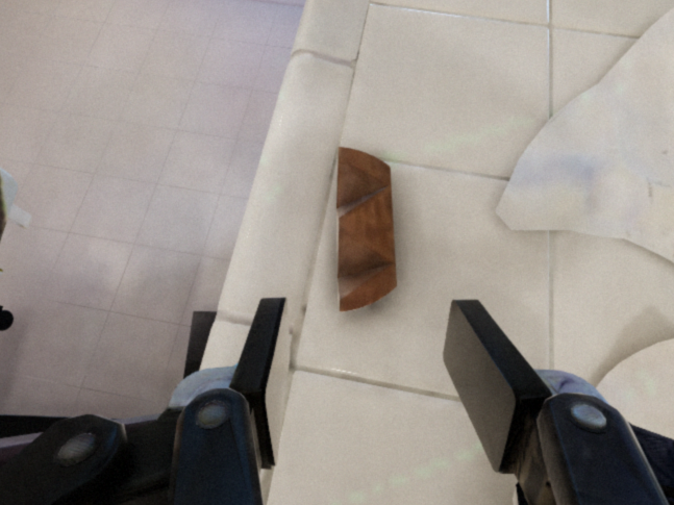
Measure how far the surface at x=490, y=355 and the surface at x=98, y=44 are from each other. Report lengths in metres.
1.853 metres
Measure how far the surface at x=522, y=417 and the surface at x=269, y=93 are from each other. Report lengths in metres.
1.459 metres
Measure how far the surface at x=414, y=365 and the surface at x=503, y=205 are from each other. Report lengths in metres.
0.088 metres
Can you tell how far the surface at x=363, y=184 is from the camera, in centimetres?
16.7 centimetres
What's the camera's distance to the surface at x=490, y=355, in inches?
3.0 inches
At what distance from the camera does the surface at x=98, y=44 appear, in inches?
56.2 inches
